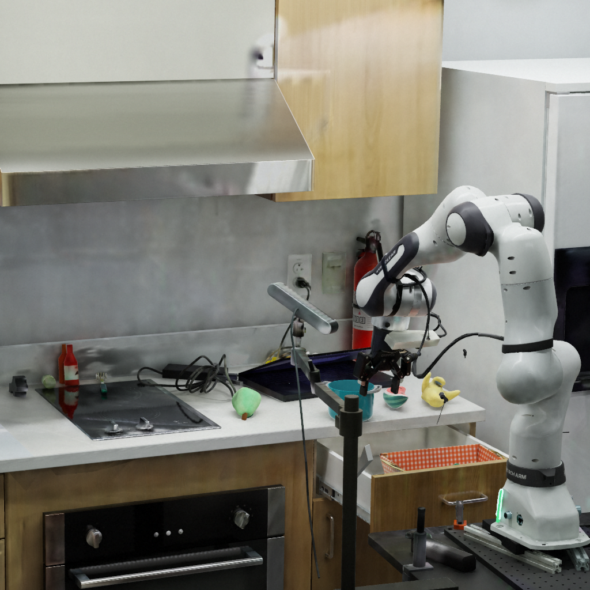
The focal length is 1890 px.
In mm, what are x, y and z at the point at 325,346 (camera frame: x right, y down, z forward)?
(82, 141, 5155)

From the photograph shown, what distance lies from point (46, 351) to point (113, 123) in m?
0.78

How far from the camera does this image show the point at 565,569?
384.7 cm

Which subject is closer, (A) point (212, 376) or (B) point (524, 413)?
(B) point (524, 413)

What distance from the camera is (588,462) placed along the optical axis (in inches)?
182.84

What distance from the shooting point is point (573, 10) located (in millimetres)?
5290

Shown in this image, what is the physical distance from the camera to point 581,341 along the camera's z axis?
461.5cm

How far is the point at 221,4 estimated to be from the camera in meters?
4.48

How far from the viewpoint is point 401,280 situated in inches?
166.96

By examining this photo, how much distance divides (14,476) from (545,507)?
119.6 cm

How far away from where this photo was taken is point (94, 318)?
4884 mm

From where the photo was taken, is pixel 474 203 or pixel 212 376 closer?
pixel 474 203

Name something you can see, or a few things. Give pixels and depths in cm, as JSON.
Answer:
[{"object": "watermelon plush toy", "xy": [388, 397], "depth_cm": 465.2}]

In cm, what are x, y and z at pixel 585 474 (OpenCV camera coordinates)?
(71.3, 44.1, 464.6)

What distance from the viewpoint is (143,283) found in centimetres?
492.1

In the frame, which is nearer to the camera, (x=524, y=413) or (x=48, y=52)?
(x=524, y=413)

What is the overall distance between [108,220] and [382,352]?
88.2 cm

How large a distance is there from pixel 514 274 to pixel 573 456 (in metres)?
0.91
